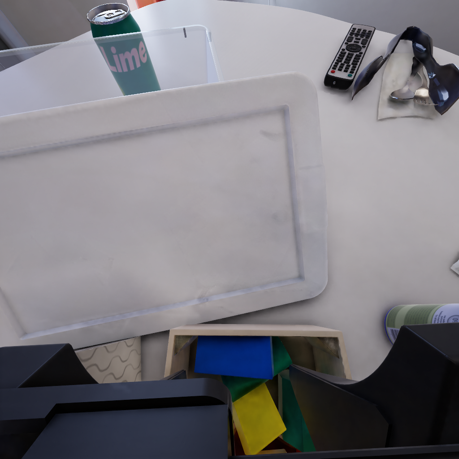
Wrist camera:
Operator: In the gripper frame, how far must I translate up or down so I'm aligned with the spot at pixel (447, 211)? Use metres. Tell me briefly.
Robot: Move the gripper 0.100 meters up.
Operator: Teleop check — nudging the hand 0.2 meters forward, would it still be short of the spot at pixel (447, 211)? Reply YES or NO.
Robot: NO
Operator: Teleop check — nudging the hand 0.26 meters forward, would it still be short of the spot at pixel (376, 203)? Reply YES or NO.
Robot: NO
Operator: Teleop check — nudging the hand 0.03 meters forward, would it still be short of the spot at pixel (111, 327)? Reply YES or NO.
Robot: YES
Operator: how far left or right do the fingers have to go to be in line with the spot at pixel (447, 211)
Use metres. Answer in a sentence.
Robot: The TCP must translate sideways to align with the spot at pixel (447, 211), by 0.279 meters right.
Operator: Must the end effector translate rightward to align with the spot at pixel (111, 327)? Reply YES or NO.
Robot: NO
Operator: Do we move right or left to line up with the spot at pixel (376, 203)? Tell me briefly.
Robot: The spot at pixel (376, 203) lies to the gripper's right.
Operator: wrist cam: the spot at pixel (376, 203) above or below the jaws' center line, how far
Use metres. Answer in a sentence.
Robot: According to the wrist camera, the spot at pixel (376, 203) sits relative to the claw's center line at 0.109 meters up.
